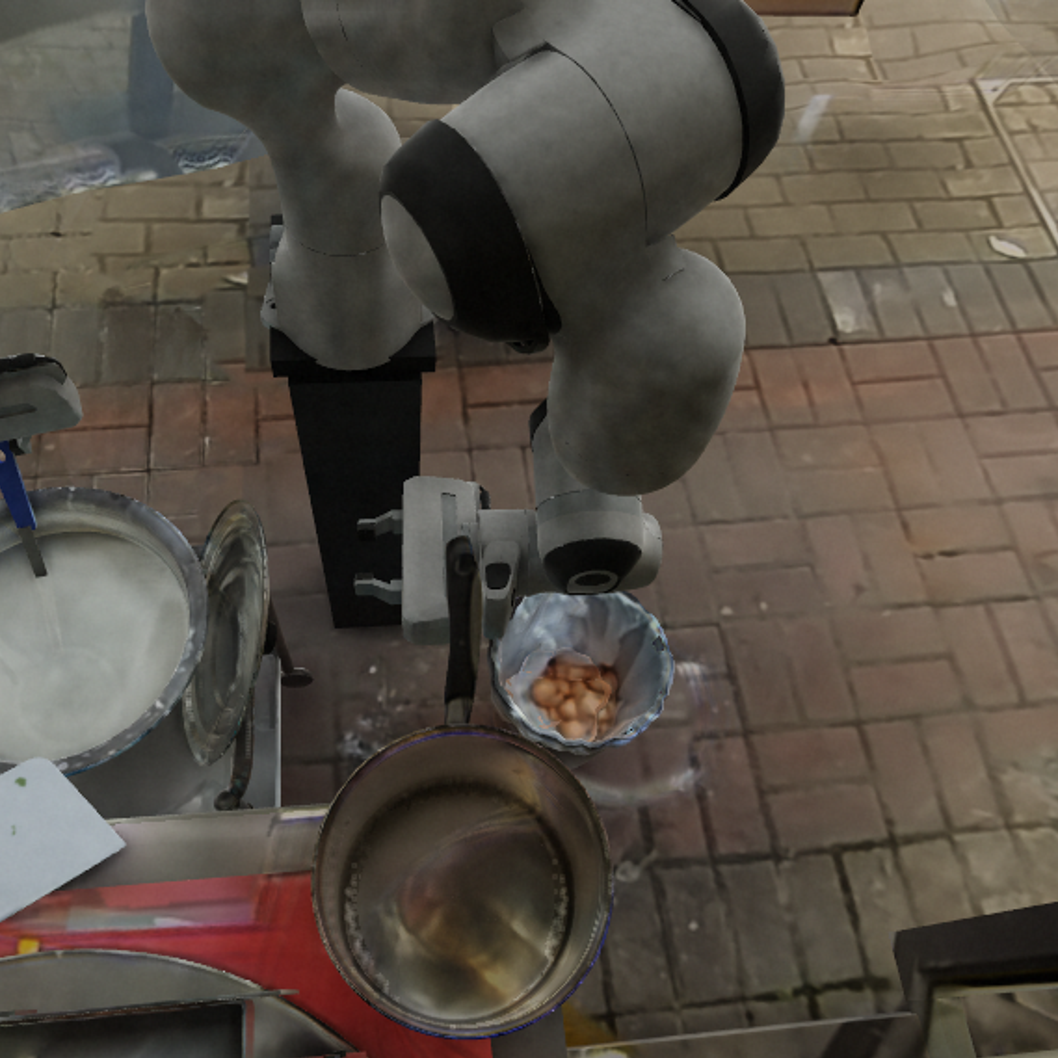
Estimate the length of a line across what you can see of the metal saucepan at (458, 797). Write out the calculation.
True size ≈ 15.7 cm
Edge pixels: (312, 866), (552, 753)
Size in the image = √((552 - 312)² + (866 - 753)²) = 265 px
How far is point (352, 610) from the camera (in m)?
1.492
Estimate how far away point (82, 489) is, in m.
0.921
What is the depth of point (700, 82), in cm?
42.5
